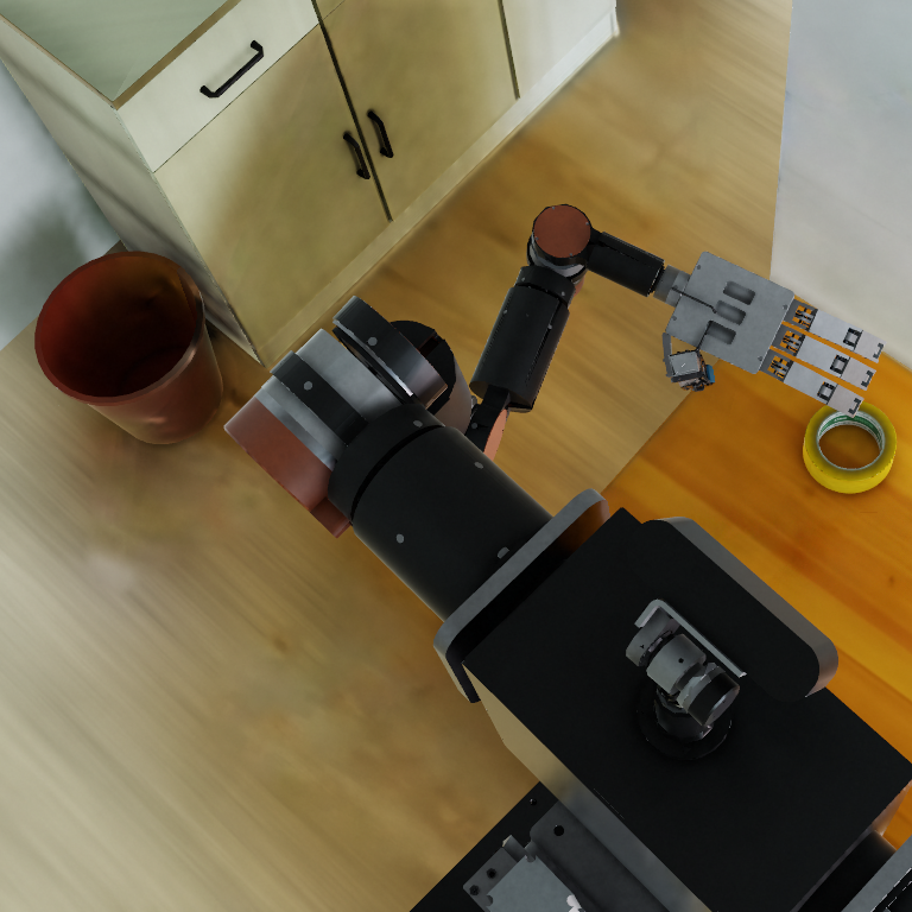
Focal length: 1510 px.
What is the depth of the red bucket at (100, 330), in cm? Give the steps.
Real size ≈ 34.6 cm
Edges: (54, 288), (223, 391)
Size in the image = √((223 − 54)² + (391 − 288)²) = 198 px
Depth = focal length × real size ÷ size in the image = 1510 × 34.6 ÷ 198 = 263.9 cm
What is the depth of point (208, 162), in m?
2.333
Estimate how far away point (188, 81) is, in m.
2.188
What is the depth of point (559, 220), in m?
1.705
